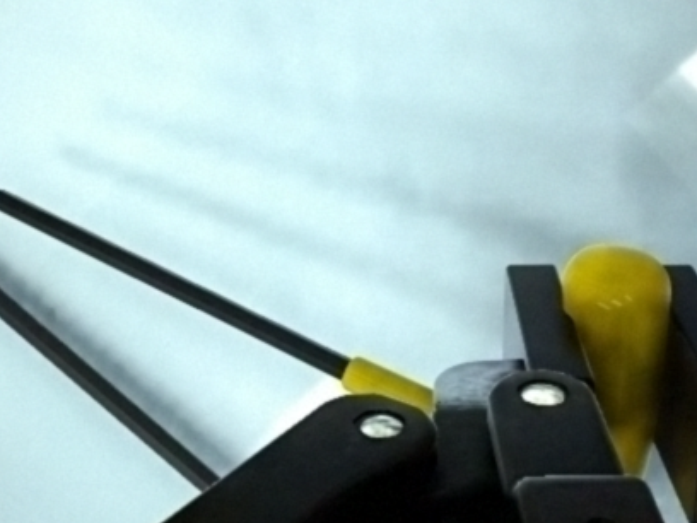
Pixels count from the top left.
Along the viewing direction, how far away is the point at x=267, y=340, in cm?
18.9
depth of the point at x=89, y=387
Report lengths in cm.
23.6
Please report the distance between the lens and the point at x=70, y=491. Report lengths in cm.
25.7
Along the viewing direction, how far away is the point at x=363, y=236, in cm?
21.3
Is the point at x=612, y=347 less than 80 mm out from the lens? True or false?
false
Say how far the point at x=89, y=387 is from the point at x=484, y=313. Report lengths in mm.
84
